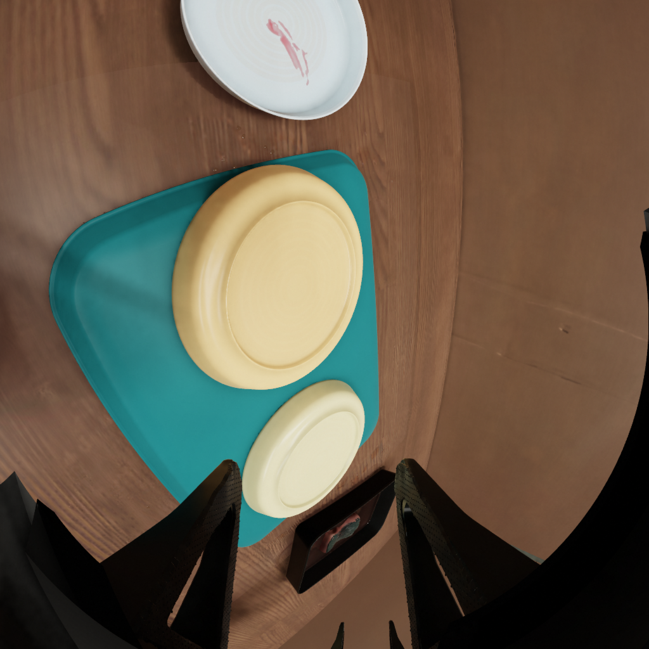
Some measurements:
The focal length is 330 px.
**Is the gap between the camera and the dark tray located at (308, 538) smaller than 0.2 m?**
No.

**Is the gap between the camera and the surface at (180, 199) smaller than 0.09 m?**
No.

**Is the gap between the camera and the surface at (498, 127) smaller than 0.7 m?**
Yes.

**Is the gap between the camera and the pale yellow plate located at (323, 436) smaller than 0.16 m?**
No.

